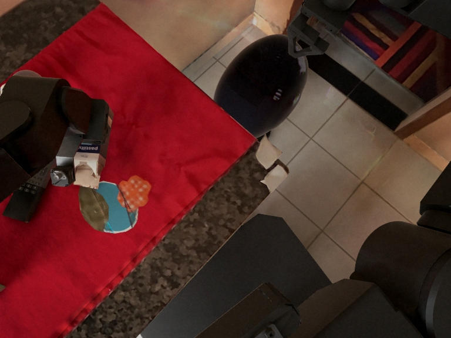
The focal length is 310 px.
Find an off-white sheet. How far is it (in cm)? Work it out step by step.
Location: (270, 155)
Endpoints: (258, 144), (274, 161)
Apparent size = sqrt((274 - 258)**2 + (161 - 144)**2) = 23 px
Actual size ~ 4.7 cm
Distance from the camera = focal length * actual size / apparent size = 310 * 4.7 / 23 = 63.3 cm
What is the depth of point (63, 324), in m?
0.523
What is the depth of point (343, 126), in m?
1.488
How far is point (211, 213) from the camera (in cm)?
58.8
